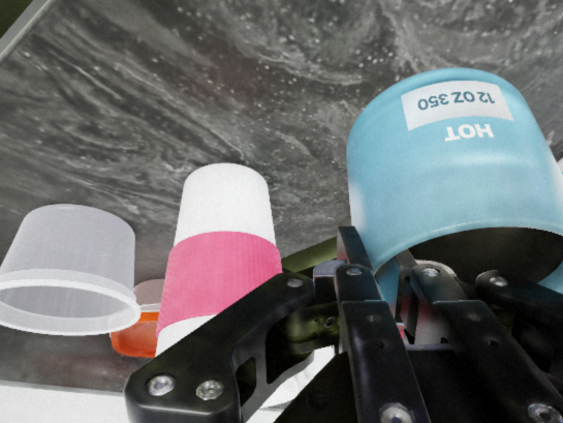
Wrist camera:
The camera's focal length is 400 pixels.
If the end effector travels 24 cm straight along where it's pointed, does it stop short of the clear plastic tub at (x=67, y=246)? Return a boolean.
False
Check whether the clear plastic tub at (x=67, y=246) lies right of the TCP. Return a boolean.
False
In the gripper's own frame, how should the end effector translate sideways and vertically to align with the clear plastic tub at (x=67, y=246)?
Left: 20.0 cm and down: 5.9 cm
